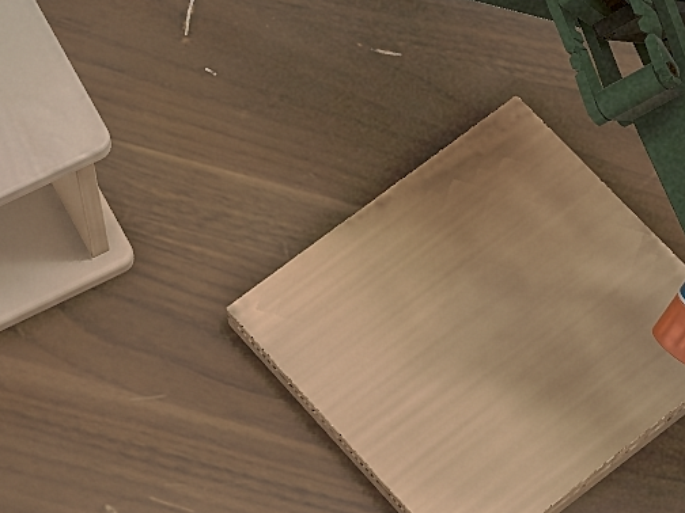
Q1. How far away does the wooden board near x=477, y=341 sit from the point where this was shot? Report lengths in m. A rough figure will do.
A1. 1.3 m

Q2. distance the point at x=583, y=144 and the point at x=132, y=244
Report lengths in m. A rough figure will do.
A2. 0.2 m

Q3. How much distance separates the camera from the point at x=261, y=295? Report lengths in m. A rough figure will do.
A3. 1.3 m

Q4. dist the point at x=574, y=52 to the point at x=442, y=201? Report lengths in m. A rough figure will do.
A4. 0.2 m

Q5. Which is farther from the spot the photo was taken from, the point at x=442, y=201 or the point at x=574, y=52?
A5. the point at x=442, y=201

